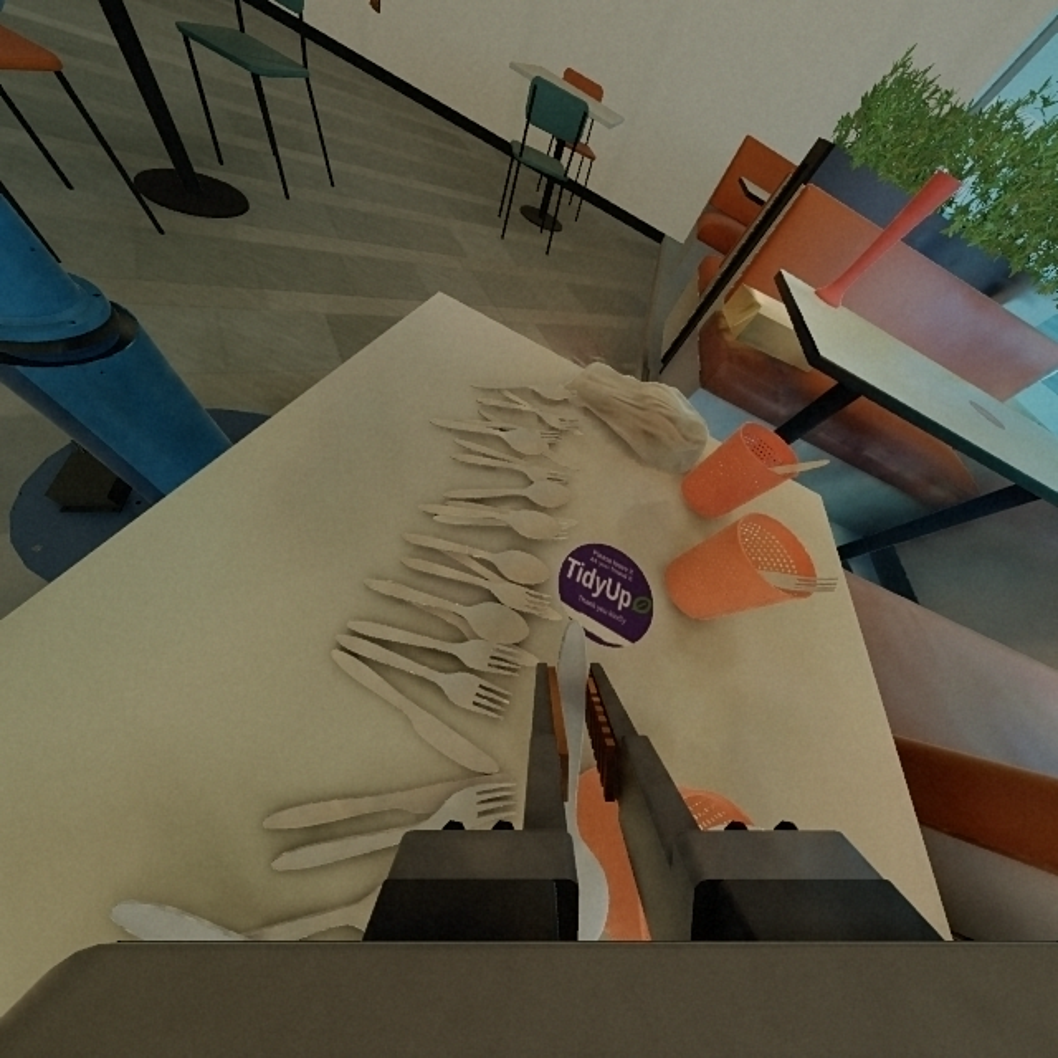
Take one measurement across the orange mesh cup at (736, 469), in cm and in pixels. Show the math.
Real size ≈ 8.1 cm
Endpoints: (722, 444), (752, 498)
Apparent size = √((752 - 722)² + (498 - 444)²) = 62 px
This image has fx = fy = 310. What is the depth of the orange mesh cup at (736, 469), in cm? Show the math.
Depth = focal length × real size / apparent size = 310 × 8.1 / 62 = 40.5 cm
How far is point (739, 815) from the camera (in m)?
0.172
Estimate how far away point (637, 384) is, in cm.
47.6
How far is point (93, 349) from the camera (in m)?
0.397
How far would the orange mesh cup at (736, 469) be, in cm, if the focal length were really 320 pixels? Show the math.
Depth = focal length × real size / apparent size = 320 × 8.1 / 62 = 41.8 cm
